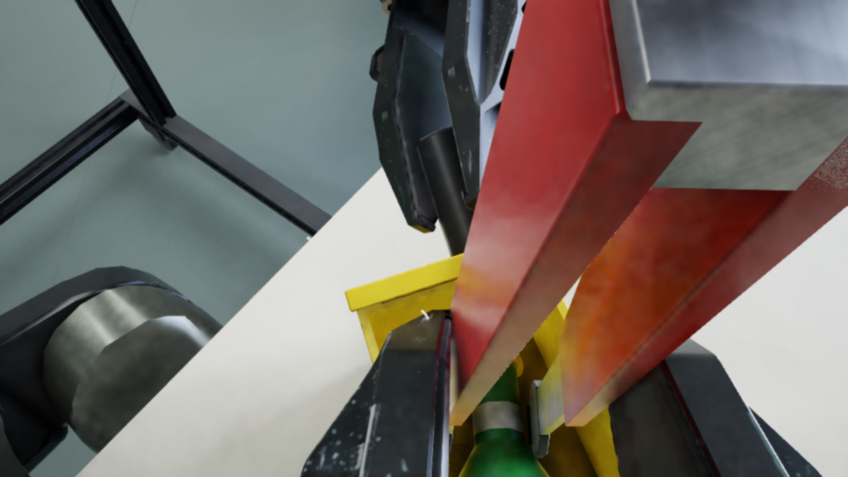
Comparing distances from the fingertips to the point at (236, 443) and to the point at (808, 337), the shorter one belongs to the point at (236, 443).
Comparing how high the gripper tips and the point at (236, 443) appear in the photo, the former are higher.
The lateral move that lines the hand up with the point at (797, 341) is 12 centimeters to the right.
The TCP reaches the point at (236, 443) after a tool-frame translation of 9 centimeters to the left, 10 centimeters down and 7 centimeters forward.
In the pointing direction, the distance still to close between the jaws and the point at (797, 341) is 11 centimeters.
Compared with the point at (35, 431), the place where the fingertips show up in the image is higher.
